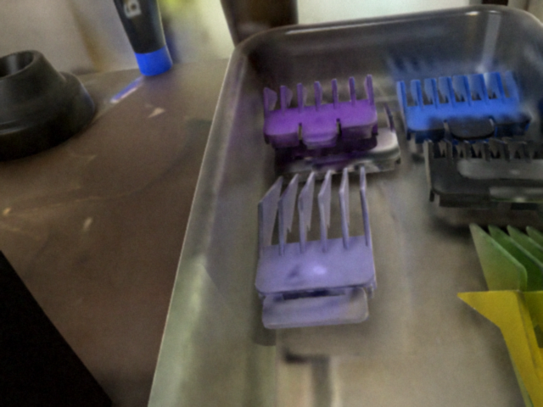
### Tell me the depth offset from point (319, 200) to the purple guide comb at pixel (355, 121). (Unit: cm) No need to be exact. Answer in JSON.
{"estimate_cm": 4}

### If I'm looking through this camera, how far away is the blue guide comb at pixel (474, 114) in cm? No need to be exact. Answer in JSON.
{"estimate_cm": 21}

### how far away is the lavender guide comb at pixel (320, 270) from the camera in this shot
(Unit: cm) No need to be exact. Answer in JSON.
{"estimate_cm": 15}

### For the black squeeze tube at pixel (138, 30) and the black guide comb at pixel (501, 186), how much farther from the camera is the first in cm? No need to be exact. Answer in JSON.
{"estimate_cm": 14}

### Depth order question: does point (515, 142) come after point (25, 325) going away from the camera? Answer in JSON.
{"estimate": true}

### So how far is the blue guide comb at pixel (474, 114) from the black squeeze tube at pixel (138, 30) in cm? No need to be exact. Answer in JSON.
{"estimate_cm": 21}

### what is distance of point (15, 400) to the camera
(Unit: cm) No need to be exact. Answer in JSON.
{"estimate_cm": 11}

### Is point (22, 82) in front of point (537, 355), as seen from the camera? Answer in JSON.
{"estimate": false}

